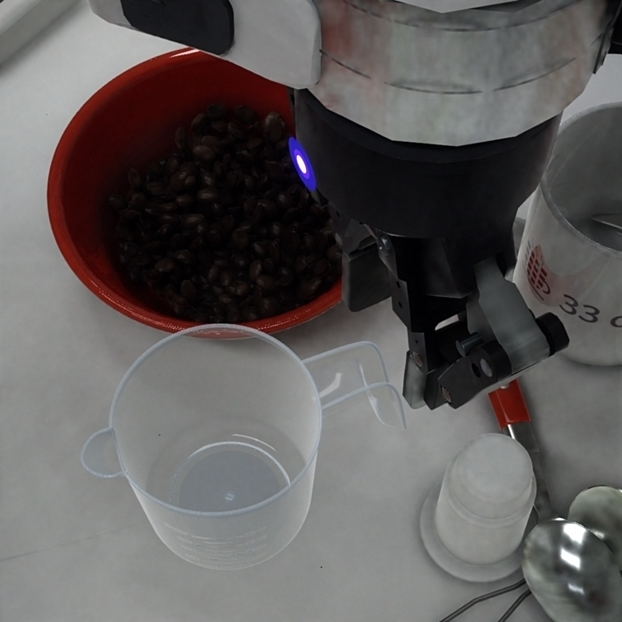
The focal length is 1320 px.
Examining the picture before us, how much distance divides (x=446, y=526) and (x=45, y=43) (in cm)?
35.0

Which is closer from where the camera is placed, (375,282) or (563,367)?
(375,282)

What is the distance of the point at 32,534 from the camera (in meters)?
0.58

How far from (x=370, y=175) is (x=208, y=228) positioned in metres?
0.29

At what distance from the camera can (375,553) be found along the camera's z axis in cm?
57.4

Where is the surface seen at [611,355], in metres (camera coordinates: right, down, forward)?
(0.138, 0.020, 0.607)

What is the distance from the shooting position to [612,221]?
1.998 feet

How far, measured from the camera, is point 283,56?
0.32 meters

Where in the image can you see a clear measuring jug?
[246,475]

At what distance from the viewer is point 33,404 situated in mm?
610

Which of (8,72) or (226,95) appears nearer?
(226,95)

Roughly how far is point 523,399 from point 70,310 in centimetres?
21.9

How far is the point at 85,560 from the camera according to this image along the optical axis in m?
0.57

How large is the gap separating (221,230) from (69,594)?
0.18 metres

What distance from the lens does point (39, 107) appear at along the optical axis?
695mm

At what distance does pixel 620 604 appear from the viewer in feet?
1.77

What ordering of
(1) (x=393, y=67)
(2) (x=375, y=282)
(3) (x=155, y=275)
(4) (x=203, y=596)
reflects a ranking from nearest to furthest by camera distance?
(1) (x=393, y=67) → (2) (x=375, y=282) → (4) (x=203, y=596) → (3) (x=155, y=275)

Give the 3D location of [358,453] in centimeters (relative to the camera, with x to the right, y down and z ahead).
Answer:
(2.2, 6.4, 59.7)
